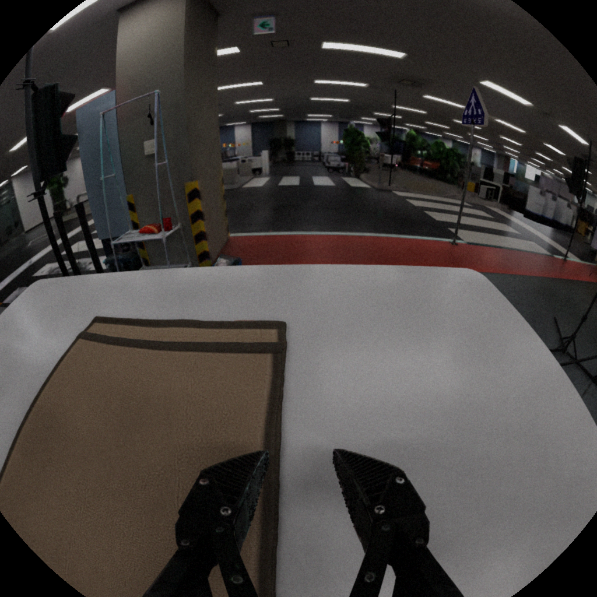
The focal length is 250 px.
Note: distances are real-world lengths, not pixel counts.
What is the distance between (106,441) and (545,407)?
0.493 m

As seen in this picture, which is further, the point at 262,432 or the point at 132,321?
the point at 132,321

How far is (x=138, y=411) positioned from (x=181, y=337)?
0.117 meters

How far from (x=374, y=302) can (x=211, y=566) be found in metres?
0.359

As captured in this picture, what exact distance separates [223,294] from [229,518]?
1.118 feet

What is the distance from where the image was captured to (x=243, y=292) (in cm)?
39.0

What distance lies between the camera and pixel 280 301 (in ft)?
1.213

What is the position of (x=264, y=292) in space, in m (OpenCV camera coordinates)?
(-0.053, -0.009, 0.389)

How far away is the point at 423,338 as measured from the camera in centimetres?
29.9

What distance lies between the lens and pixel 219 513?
2.89 inches

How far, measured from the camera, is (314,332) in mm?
315

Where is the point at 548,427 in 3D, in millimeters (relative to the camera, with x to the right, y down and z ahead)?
(288, 149, 160)

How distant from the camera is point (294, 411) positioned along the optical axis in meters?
0.223

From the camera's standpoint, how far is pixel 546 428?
6.28 inches

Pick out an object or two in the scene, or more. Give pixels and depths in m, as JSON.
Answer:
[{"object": "rack", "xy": [154, 236], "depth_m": 1.682}]

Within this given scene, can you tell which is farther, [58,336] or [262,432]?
[58,336]

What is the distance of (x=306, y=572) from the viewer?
0.335 feet

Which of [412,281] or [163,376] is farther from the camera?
[412,281]
